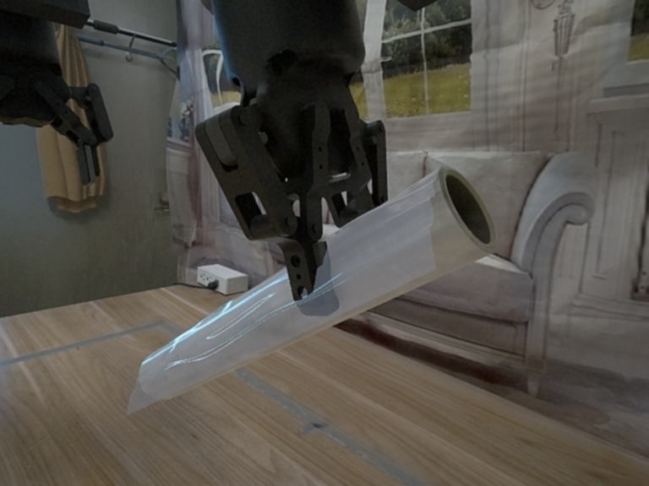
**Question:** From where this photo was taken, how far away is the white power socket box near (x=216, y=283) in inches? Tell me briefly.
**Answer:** About 41.1 inches.

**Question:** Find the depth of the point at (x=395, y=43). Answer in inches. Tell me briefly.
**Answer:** 26.4 inches.

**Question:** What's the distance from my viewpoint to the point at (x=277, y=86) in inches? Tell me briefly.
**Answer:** It's 7.3 inches away.

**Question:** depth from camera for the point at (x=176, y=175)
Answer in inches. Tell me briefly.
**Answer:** About 42.6 inches.

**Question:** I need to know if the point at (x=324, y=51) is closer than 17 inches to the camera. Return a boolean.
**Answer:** True

